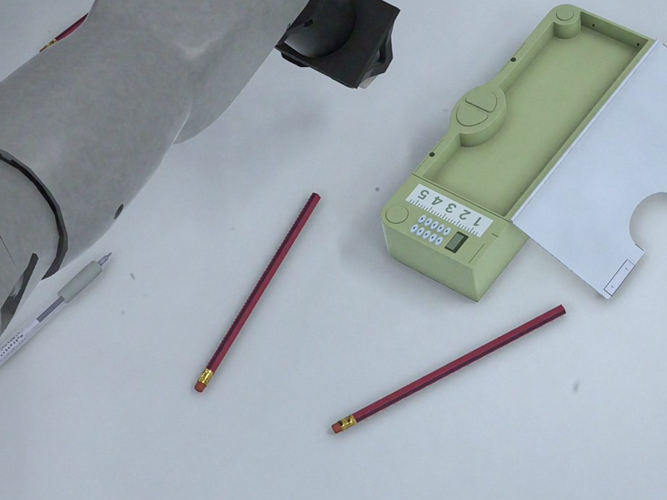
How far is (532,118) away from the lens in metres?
1.540

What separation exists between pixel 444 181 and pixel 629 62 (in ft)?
0.585

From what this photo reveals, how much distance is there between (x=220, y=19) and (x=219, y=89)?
0.050 m

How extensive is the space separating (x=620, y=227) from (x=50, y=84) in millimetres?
518

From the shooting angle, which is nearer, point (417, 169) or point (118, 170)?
point (118, 170)

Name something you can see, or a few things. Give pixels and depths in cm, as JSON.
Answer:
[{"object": "red pencil", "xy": [519, 331], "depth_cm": 145.2}, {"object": "green pencil case", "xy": [587, 169], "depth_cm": 149.2}, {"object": "pen", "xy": [30, 328], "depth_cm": 151.6}]

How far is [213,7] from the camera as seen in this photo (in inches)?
48.47

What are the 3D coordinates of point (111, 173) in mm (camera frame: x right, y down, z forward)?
(-125, -43, 1127)

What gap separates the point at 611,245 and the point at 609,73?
0.158m

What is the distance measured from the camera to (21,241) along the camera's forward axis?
1.058 m

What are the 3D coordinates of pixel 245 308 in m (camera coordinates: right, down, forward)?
(-0.066, 0.044, 1.501)

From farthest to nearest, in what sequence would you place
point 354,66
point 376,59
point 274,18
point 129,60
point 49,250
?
point 376,59 > point 354,66 > point 274,18 > point 129,60 > point 49,250

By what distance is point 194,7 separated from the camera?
1.226 metres

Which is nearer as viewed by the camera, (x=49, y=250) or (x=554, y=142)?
(x=49, y=250)

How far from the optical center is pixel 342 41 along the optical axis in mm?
1440

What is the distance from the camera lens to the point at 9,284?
3.423ft

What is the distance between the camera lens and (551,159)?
1510 millimetres

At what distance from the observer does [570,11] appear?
5.169ft
